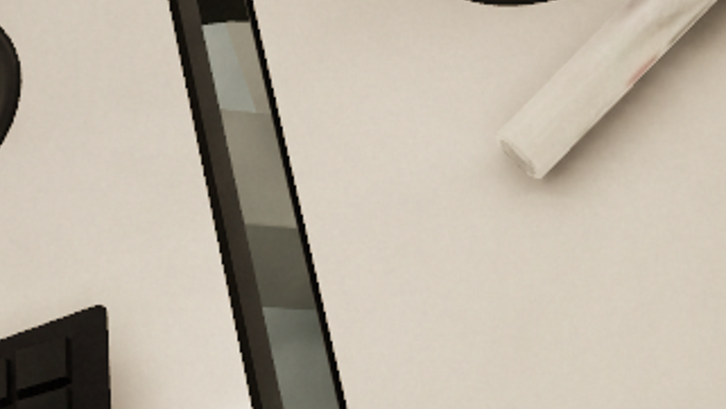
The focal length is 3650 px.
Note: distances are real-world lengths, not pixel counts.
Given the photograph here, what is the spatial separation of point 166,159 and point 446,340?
0.12 m

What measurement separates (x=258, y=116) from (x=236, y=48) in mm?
88

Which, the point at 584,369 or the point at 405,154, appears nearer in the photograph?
the point at 584,369

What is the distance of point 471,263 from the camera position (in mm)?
1060

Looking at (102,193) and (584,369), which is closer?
(584,369)

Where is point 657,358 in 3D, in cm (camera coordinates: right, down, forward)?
(8.1, 4.3, 101.8)

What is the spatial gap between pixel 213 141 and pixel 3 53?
0.08 meters

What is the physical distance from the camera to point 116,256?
1101mm

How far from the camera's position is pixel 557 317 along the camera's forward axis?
1.04 m

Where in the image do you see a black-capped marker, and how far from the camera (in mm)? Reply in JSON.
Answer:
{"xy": [602, 77], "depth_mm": 1060}

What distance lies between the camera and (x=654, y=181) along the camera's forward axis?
3.457 feet

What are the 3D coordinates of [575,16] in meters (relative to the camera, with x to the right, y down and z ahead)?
(0.064, -0.056, 1.100)

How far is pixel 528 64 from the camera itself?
1.10 m

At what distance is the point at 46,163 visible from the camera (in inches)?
44.60

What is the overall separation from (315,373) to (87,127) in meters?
0.93

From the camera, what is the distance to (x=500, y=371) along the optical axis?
3.394 feet

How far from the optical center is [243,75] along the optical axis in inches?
86.97
